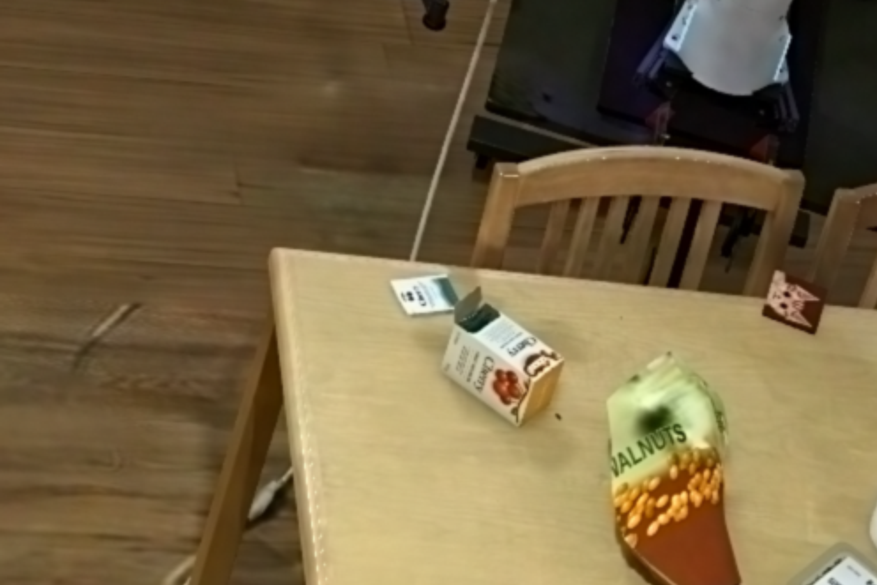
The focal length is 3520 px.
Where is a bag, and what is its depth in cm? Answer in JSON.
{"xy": [683, 504], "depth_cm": 436.7}
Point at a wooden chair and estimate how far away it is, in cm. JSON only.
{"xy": [660, 179], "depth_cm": 483.4}
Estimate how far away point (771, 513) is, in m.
4.522
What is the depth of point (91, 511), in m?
5.238
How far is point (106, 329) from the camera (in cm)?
552.3
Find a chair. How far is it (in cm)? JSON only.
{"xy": [856, 204], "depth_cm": 487.2}
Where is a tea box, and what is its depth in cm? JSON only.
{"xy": [504, 386], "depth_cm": 448.4}
